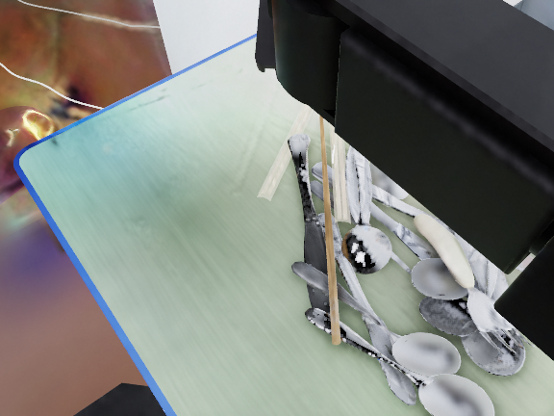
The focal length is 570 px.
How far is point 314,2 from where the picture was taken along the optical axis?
0.758ft

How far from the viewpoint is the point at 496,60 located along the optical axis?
196 mm

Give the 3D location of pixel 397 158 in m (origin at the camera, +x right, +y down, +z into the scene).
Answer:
(0.050, -0.021, 0.239)

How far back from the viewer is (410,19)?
20.7 cm

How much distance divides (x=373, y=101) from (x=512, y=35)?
54mm

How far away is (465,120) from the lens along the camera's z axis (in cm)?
19.6

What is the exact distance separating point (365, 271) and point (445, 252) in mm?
70

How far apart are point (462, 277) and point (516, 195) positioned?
29.2 centimetres

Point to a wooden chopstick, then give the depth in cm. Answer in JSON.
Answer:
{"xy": [332, 273], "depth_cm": 48.8}

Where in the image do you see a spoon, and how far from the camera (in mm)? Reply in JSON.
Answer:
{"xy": [369, 259], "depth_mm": 503}

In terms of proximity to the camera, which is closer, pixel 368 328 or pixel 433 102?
pixel 433 102

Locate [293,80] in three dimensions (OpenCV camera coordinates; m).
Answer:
(0.008, -0.060, 0.269)

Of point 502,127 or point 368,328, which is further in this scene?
point 368,328

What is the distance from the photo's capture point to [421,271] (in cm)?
49.1

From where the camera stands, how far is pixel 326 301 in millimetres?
485

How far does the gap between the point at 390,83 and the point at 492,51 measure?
36mm

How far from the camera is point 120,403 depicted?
983mm

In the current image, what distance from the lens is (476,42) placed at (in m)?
0.200

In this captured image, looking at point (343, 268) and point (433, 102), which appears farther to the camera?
point (343, 268)
